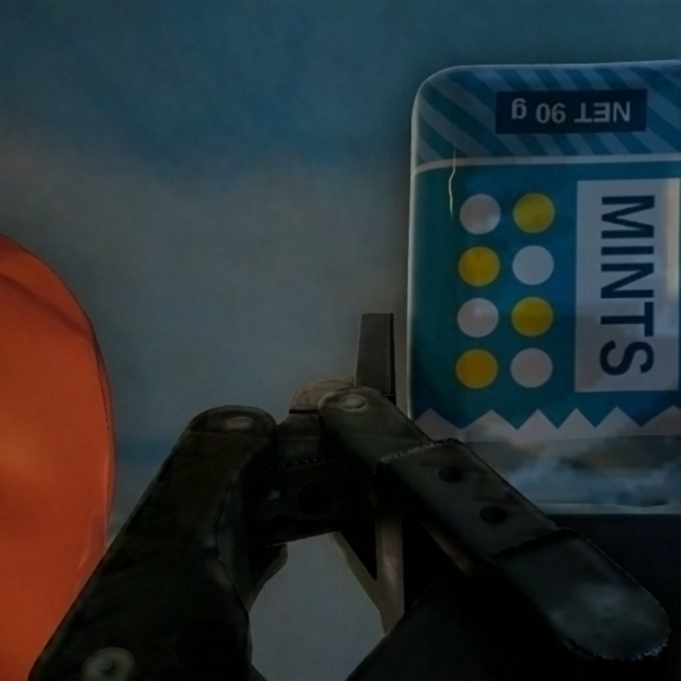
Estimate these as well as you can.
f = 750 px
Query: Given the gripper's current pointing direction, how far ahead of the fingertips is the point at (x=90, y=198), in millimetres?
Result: 29mm
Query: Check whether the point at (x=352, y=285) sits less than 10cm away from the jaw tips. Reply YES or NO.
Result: YES
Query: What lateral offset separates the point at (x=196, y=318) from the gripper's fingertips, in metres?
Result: 0.082m to the left
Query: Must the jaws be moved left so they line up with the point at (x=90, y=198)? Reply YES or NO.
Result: YES
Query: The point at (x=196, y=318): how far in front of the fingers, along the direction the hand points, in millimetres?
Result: 16mm
